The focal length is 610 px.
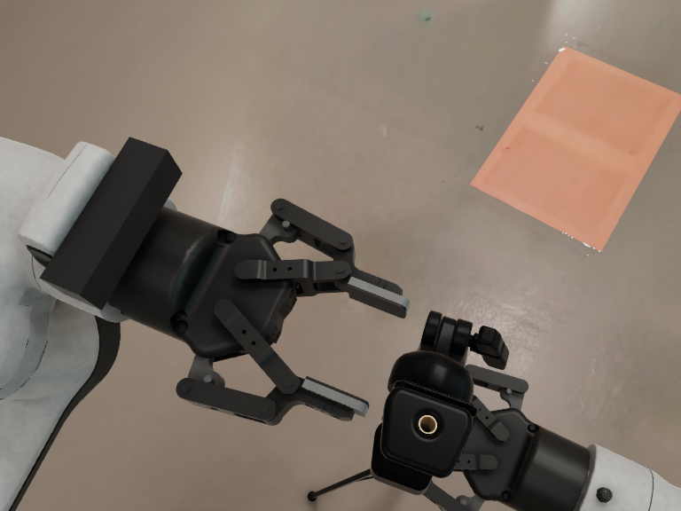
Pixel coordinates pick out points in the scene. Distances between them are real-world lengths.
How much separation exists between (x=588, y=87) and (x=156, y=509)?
1.29 m

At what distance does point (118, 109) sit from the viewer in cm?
150.6

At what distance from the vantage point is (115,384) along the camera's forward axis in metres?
1.22

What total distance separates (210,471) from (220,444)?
1.96 inches

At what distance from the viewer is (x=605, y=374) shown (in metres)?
1.16

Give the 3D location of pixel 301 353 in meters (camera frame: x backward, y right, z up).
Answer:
(-1.220, -0.079, -0.195)

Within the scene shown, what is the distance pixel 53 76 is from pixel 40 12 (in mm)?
238

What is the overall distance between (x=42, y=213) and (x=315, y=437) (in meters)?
0.92

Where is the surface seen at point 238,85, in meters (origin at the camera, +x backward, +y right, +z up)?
(-1.509, -0.252, 0.418)

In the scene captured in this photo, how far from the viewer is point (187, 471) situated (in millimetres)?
1143

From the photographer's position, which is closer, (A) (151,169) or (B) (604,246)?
(A) (151,169)

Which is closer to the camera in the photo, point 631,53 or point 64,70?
point 631,53

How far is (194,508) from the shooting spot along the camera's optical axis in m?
1.12

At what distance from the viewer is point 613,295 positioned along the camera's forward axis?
4.006 feet

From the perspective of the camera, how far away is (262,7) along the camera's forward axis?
5.281ft

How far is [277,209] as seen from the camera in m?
0.39

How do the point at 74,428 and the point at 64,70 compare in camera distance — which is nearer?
the point at 74,428
